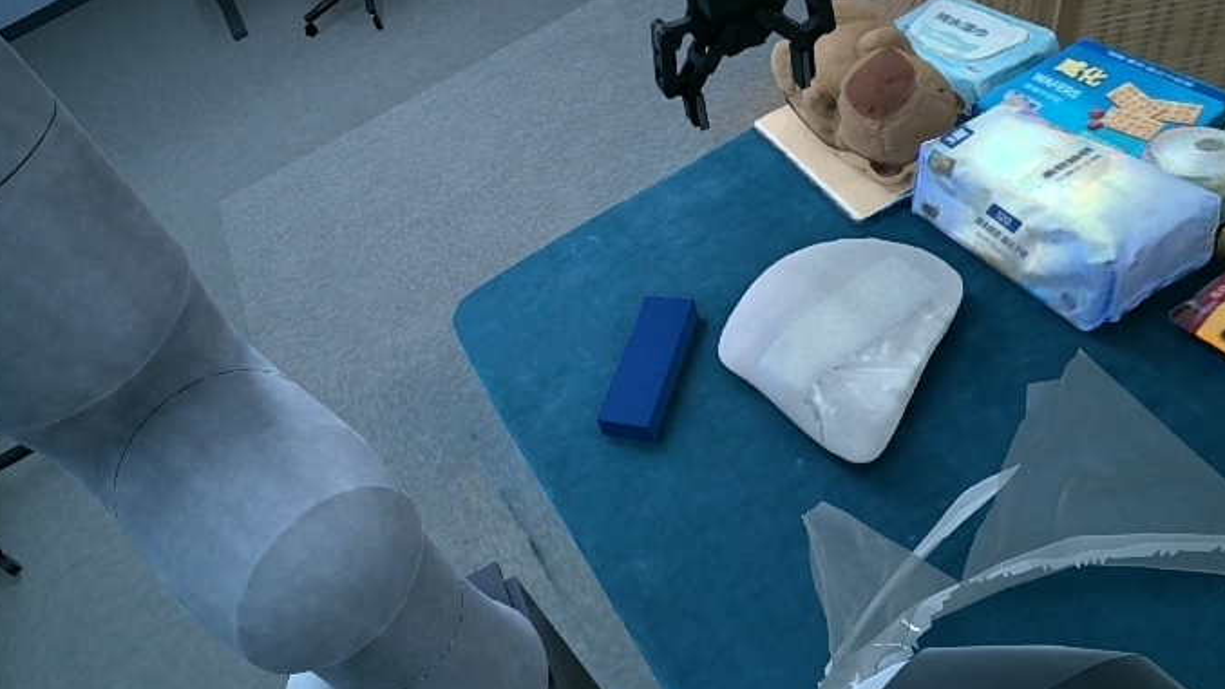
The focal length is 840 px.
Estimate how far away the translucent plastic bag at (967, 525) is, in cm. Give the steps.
Real span ≈ 24.2 cm
Opposite edges: (814, 579), (1190, 449)
Span in the image = sqrt((1190 - 814)^2 + (579 - 449)^2) = 398 px
Depth = focal length * real span / span in the image = 840 * 24.2 / 398 = 51.1 cm
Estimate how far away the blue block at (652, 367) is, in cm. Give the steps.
Real span ≈ 5.6 cm
Opposite edges: (620, 356), (676, 376)
Span in the image = sqrt((676 - 620)^2 + (376 - 356)^2) = 59 px
Depth = focal length * real span / span in the image = 840 * 5.6 / 59 = 79.7 cm
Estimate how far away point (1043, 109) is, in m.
0.819
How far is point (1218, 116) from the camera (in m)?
0.754
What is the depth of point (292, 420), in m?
0.381
